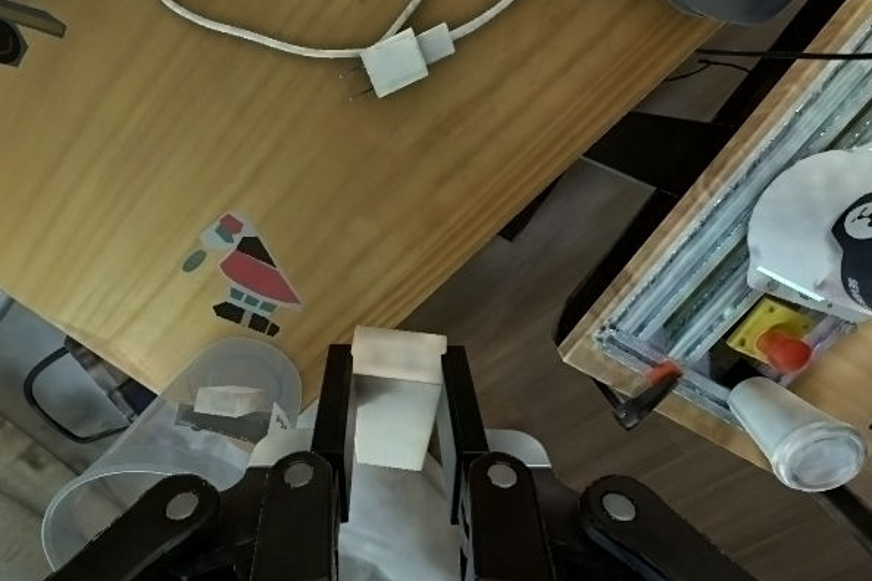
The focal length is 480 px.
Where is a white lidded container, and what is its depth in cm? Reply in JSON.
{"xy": [799, 436], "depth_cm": 50.3}
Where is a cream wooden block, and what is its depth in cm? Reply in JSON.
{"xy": [403, 377], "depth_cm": 11.7}
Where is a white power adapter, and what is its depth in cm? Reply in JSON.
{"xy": [400, 59], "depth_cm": 24.5}
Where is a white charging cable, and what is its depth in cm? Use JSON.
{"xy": [440, 36], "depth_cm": 24.5}
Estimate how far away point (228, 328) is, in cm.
33.8
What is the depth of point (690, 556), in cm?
7.2
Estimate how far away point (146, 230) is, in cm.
31.1
